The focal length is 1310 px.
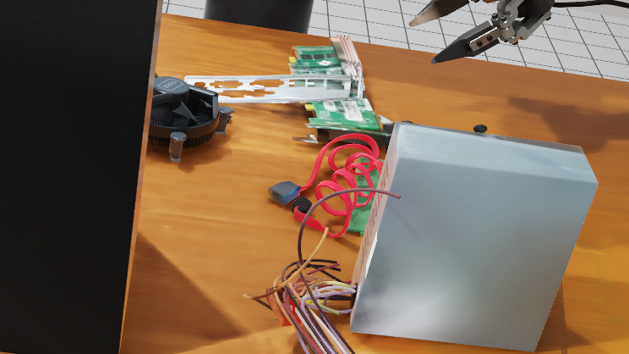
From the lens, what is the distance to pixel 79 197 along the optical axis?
0.82 m

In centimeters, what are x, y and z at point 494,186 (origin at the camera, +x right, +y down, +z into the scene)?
(12.6, 0.7, 91.5)

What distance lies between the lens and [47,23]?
76.5 cm

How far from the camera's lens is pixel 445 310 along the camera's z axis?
97.1 centimetres

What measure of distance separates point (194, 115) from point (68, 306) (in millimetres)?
367

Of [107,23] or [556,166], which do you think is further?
[556,166]

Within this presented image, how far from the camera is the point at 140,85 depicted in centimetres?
78.5

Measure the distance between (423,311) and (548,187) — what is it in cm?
13.5

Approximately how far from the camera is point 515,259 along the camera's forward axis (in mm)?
950

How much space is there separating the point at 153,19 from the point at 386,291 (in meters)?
0.30

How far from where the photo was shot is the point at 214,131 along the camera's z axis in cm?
120.4

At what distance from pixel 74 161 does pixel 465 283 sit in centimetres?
31.0

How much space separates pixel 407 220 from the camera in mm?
926

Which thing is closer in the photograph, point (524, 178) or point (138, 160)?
point (138, 160)

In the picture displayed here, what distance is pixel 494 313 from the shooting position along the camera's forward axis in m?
0.98

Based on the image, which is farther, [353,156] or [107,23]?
[353,156]

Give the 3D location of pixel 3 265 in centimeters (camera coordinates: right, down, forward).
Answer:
(-20.1, 5.7, 84.7)
